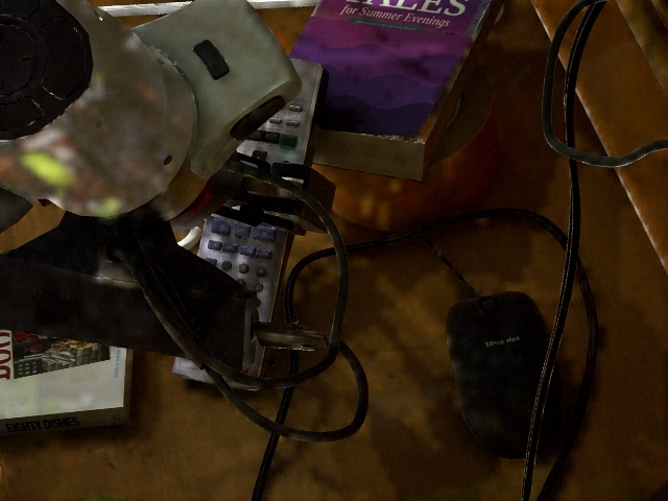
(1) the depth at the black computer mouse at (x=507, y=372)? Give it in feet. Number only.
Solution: 4.0
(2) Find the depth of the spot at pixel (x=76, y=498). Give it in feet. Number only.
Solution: 4.1
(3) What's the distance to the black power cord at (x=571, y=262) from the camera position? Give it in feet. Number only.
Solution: 2.9
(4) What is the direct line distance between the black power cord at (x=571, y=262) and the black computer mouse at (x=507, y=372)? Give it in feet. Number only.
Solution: 1.2
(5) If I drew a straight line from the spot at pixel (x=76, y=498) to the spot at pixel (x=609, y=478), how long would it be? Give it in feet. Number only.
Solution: 0.9
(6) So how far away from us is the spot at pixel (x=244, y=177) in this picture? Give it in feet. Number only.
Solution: 3.9
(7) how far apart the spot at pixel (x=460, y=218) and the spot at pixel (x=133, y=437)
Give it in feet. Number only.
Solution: 0.8
